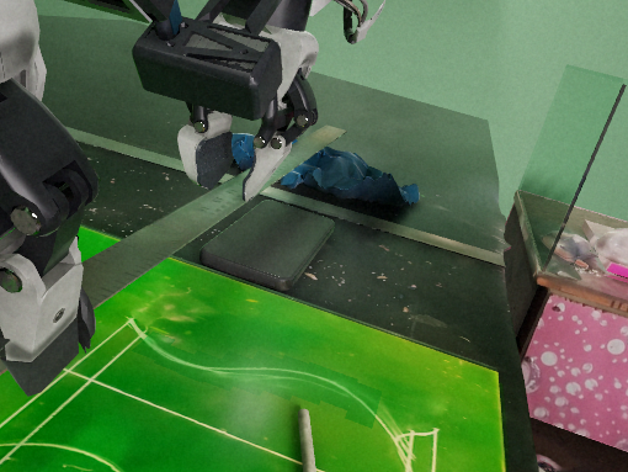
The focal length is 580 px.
Query: At what distance from the camera does the long ruler located at (456, 247) appear (meters)? Leave out the unit.
Result: 0.628
Query: What's the camera's distance to the point at (219, 77) (meters)? Leave out the unit.
Result: 0.272
Query: please estimate depth for the blue cloth located at (371, 187)
Give it in meters. Leave out the unit.
Result: 0.663
Query: Between the blue cloth located at (371, 187) and the long ruler located at (456, 247), what's the distance (meters)? Leave out the unit.
Result: 0.115
Query: Quick one: how much further out is the black phone located at (298, 233) than the point at (4, 385) (meters)? Leave out the unit.
Result: 0.258
Query: Answer this for the image: the point at (346, 123) closer to the camera than the point at (84, 237)? True or false?
Result: False
Query: Given 0.6 metres, is the point at (366, 24) nearer the camera than that? True or false?
Result: True
Query: For the point at (47, 414) and the point at (46, 258), how much farther from the camera is the first (meters)? Leave out the unit.
Result: 0.115
